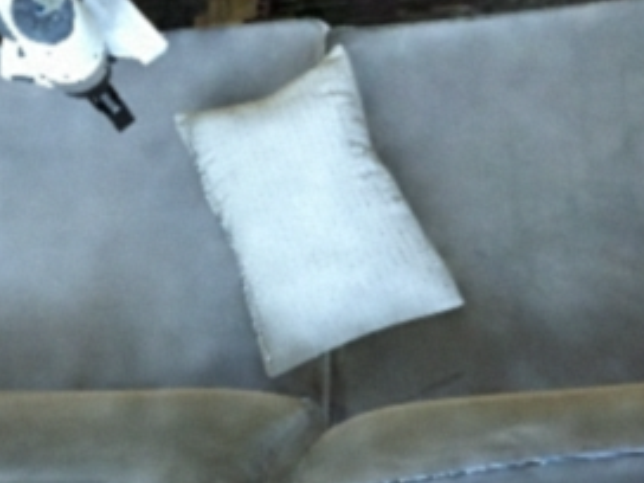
Q1. Straight-line distance, point <325, 301> to point <585, 10>?
[a] 0.60 meters
[b] 0.97 meters
A1. a

Q2. Point <493, 335>: less than 0.6 meters from camera?
[a] No
[b] Yes
A2. a

Q3. does the camera sit more than 0.7 meters from point <460, 27>
[a] No
[b] Yes
A3. b

Q4. How far into the scene is point <585, 10>, counting from the camera?
[a] 0.88 meters
[b] 0.48 meters
[c] 1.61 meters
[d] 0.26 meters
A4. c

Q5. For this image, determine the depth of point <294, 249>.
[a] 1.45 meters
[b] 0.57 meters
[c] 0.36 meters
[d] 0.91 meters
A5. a

Q6. So how far away from us is point <325, 301> in this picture?
[a] 0.66 meters
[b] 1.44 meters
A6. b

